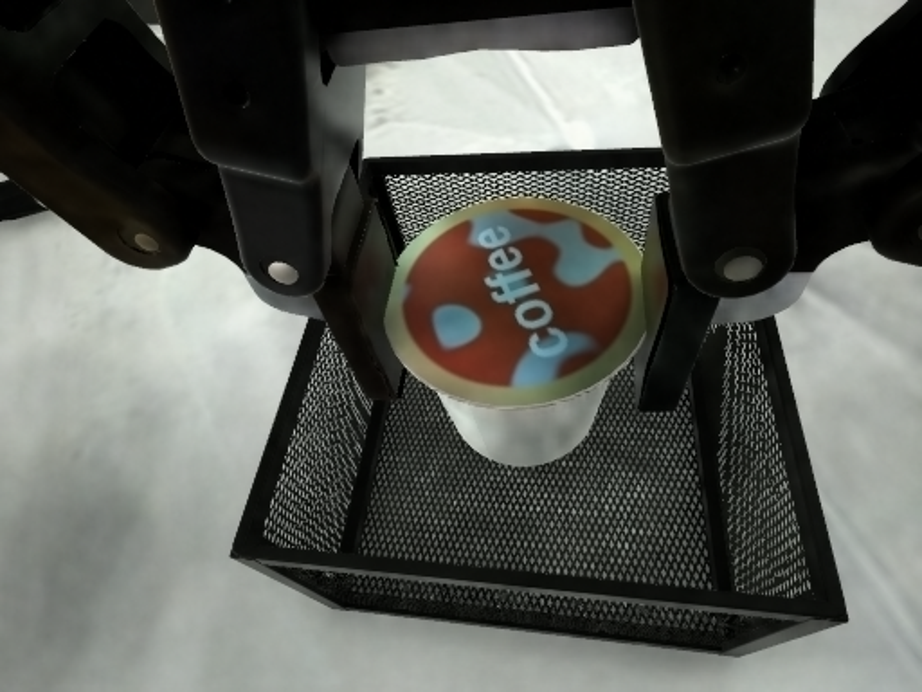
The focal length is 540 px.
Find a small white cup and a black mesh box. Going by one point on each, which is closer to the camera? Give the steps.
Small white cup: at (508, 341), depth ≈ 9.5 cm
Black mesh box: at (703, 382), depth ≈ 15.7 cm
Compare the depths: 9.5 < 15.7
Closer to the camera: small white cup
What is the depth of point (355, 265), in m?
0.085
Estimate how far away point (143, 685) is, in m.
0.138
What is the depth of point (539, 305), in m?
0.099
